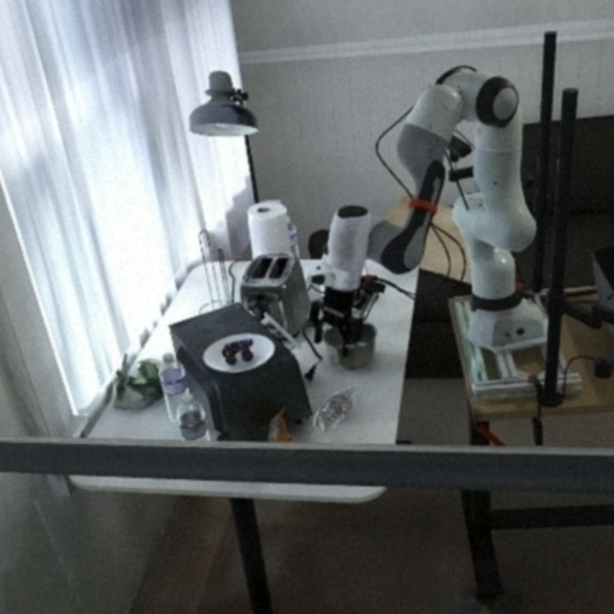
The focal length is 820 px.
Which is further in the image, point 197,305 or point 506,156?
point 197,305

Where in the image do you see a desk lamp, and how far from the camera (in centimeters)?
(238,122), 247.2 centimeters

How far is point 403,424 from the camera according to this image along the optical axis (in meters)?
3.220

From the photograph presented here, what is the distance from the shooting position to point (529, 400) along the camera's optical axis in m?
2.047

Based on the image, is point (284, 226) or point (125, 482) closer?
point (125, 482)

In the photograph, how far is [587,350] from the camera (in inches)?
87.08

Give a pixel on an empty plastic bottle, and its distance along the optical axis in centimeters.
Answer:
[339,402], 203.9 centimeters

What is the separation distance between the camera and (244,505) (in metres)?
2.008

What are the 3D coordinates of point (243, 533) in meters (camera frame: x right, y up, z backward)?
(-0.163, -0.581, -2.066)

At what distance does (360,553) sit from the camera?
2.643 metres

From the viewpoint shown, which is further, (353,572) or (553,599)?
(353,572)

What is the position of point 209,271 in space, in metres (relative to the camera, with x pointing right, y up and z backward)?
(-0.345, 0.124, -2.892)

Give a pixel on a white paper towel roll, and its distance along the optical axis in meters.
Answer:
(274, 224), 2.539 meters

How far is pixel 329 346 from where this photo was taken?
2.232 meters

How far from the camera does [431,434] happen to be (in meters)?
3.148

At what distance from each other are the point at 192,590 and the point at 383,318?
3.493 feet

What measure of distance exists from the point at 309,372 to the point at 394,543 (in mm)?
804

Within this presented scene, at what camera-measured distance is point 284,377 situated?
77.21 inches

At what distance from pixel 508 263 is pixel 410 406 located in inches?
51.33

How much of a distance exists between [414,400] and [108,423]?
60.89 inches

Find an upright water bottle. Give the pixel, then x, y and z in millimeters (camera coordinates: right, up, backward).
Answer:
(176,376), at (-327, -174, -2037)
